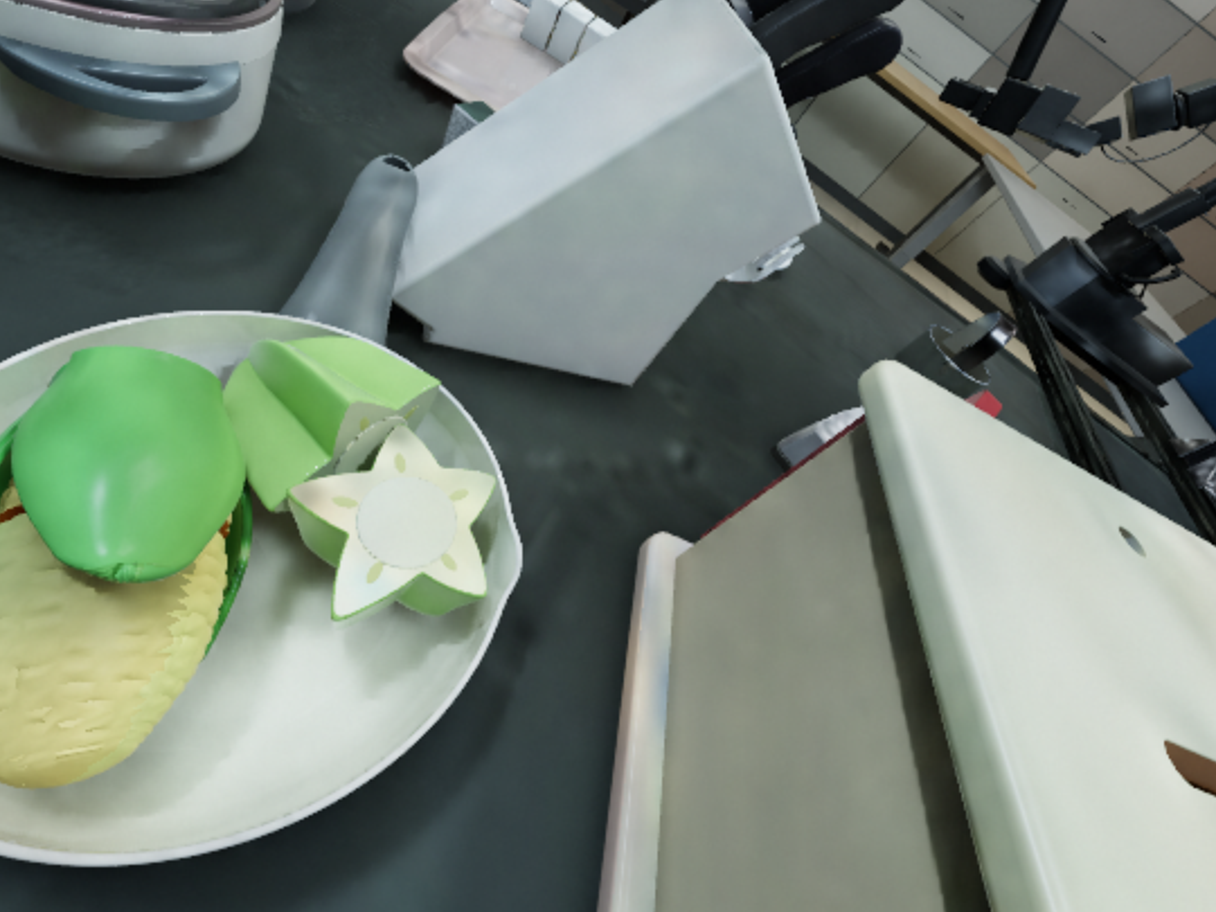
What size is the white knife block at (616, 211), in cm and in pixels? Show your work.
Actual size ~ 14.2 cm
Opposite edges: (426, 342), (782, 99)
Size in the image = sqrt((782 - 426)**2 + (342 - 99)**2) = 431 px
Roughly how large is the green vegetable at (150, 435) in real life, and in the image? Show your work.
Actual size ~ 4.8 cm
Opposite edges: (54, 556), (204, 368)
Size in the image = sqrt((204 - 54)**2 + (556 - 368)**2) = 241 px
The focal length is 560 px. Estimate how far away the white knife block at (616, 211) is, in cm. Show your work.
Distance from the camera = focal length * actual size / size in the image = 560 * 14.2 / 431 = 18.5 cm
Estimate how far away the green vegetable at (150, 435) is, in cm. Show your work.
Distance from the camera = focal length * actual size / size in the image = 560 * 4.8 / 241 = 11.2 cm
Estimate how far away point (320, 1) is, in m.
0.338
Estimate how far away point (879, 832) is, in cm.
9.2
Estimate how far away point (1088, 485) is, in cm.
14.5
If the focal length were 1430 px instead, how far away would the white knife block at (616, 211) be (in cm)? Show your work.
Distance from the camera = focal length * actual size / size in the image = 1430 * 14.2 / 431 = 47.1 cm
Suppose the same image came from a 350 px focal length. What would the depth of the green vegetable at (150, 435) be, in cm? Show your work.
Distance from the camera = focal length * actual size / size in the image = 350 * 4.8 / 241 = 7.0 cm
